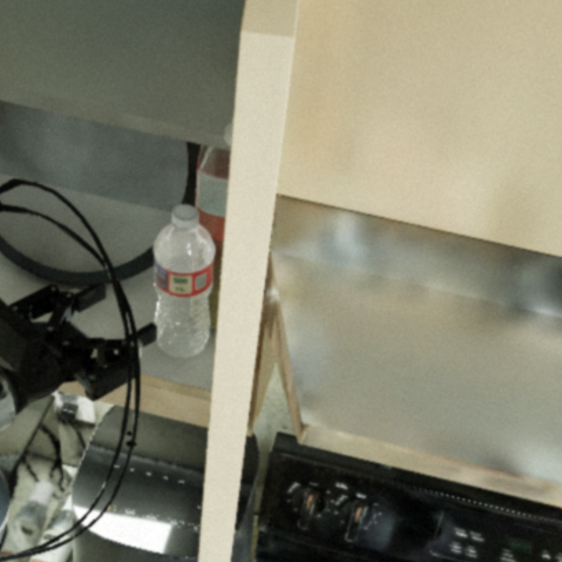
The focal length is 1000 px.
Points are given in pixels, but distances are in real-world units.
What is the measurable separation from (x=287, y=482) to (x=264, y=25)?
46.99 inches

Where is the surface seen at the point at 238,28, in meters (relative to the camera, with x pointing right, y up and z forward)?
(-0.043, 0.258, 1.026)

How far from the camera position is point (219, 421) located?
0.494m

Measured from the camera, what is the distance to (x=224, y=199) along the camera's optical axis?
1049 millimetres

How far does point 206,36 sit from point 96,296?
0.975 feet

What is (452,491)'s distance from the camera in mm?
1434

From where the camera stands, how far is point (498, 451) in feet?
2.798

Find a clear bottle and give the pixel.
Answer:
(191, 312)

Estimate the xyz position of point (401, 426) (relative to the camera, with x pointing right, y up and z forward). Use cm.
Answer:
(10.4, -12.5, 86.2)

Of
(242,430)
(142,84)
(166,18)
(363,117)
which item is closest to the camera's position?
(242,430)

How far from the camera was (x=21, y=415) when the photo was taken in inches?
60.51

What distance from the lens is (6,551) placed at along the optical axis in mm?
1515

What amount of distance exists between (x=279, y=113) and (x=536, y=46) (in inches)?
16.92

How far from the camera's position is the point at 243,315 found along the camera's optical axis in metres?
0.440

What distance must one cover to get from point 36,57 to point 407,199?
38.1 cm

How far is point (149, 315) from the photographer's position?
3.944ft

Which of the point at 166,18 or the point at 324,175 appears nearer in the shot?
the point at 324,175

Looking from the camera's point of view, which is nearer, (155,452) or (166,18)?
(166,18)
